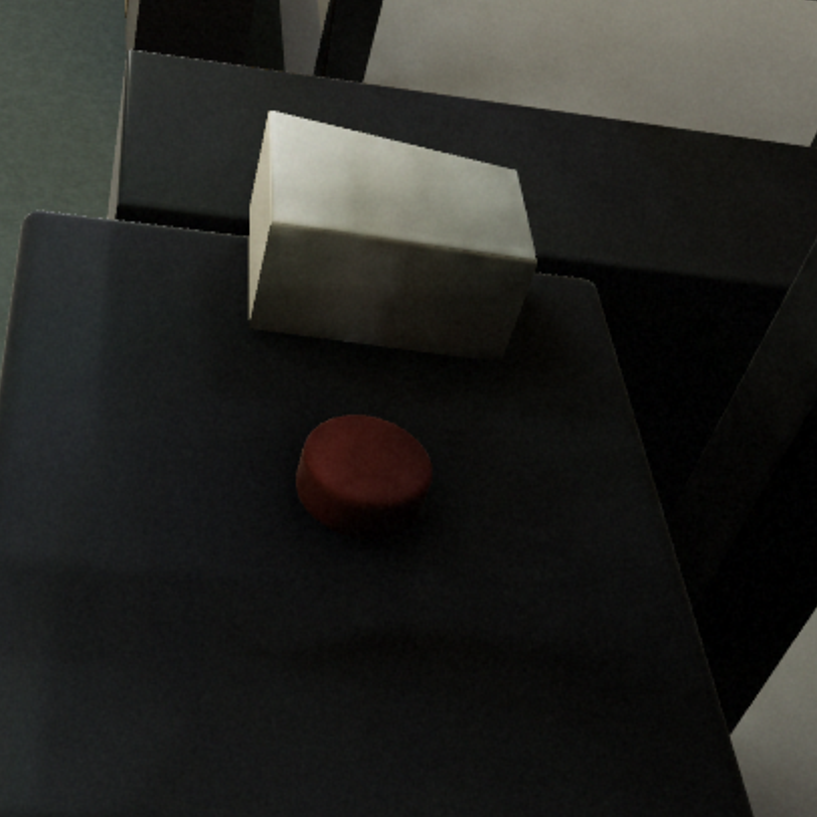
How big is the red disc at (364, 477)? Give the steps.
Physical size ≈ 4.7 cm
Edge pixels: (302, 456), (426, 498)
Apparent size = √((426 - 302)² + (498 - 456)²) = 131 px
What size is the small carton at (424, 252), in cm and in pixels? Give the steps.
Physical size ≈ 11.9 cm
Edge pixels: (249, 217), (533, 274)
Apparent size = √((533 - 249)² + (274 - 217)²) = 290 px
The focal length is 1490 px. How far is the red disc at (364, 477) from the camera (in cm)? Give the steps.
Distance from the camera = focal length · physical size / apparent size = 1490 · 4.7 / 131 = 53.5 cm
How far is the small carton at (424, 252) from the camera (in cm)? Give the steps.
Distance from the camera = focal length · physical size / apparent size = 1490 · 11.9 / 290 = 61.1 cm
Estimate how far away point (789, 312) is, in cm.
52.9
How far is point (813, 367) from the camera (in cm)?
50.8
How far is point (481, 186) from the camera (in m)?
0.61
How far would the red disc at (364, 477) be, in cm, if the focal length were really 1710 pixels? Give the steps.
Distance from the camera = focal length · physical size / apparent size = 1710 · 4.7 / 131 = 61.4 cm
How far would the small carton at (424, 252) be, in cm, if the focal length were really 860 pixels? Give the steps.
Distance from the camera = focal length · physical size / apparent size = 860 · 11.9 / 290 = 35.3 cm
